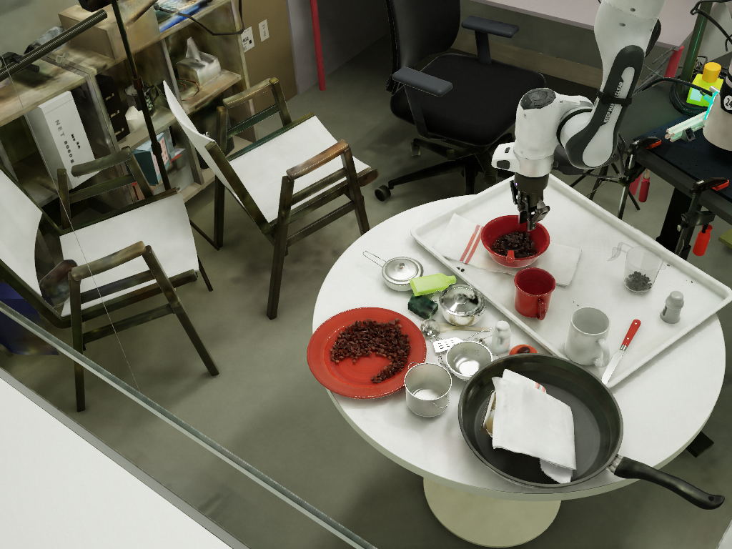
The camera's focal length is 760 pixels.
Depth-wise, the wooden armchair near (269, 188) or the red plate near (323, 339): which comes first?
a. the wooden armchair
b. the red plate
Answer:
b.
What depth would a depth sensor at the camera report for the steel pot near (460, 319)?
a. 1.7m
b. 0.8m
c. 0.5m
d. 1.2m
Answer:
a.
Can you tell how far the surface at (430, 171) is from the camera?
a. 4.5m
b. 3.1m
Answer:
b.
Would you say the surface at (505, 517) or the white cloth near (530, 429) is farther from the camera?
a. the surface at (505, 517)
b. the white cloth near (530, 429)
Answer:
a.
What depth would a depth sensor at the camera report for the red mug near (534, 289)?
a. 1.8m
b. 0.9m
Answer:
a.
